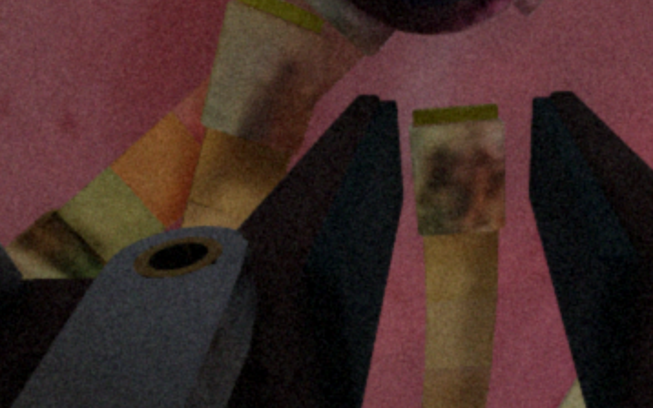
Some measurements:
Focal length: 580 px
### How far back from the lens is pixel 482,214? No need to be exact.
approx. 4 inches

### please estimate depth for the watch at pixel 460,155
No need to be exact.
approx. 4 inches

### From where this photo was taken, how far away is pixel 611,279? No need to be exact.
approx. 2 inches

### Where along the depth axis is pixel 155,168, counting from the camera? No need to be exact.
approx. 5 inches

### Say the depth of pixel 611,195. No need to be exact.
approx. 2 inches

### Along the viewing direction, how far away is pixel 374,8? No need to be exact.
approx. 4 inches

